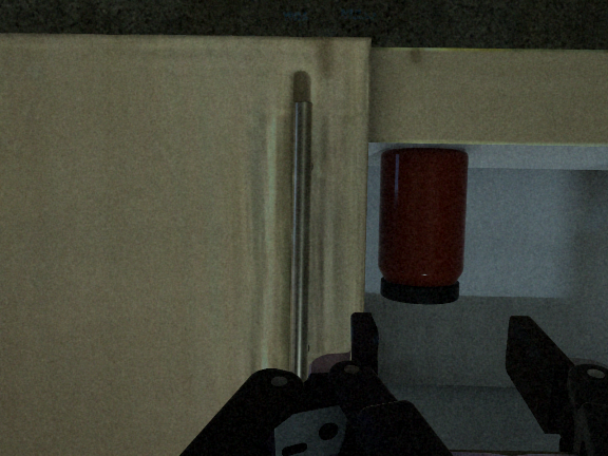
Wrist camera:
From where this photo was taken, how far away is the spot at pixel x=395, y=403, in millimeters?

around 96 mm

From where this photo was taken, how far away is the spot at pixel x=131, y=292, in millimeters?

around 343 mm

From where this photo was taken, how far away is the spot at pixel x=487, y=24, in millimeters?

around 576 mm

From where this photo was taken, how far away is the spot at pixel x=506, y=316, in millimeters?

around 597 mm

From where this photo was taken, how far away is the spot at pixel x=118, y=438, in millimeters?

around 353 mm

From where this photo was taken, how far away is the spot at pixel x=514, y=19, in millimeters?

around 572 mm

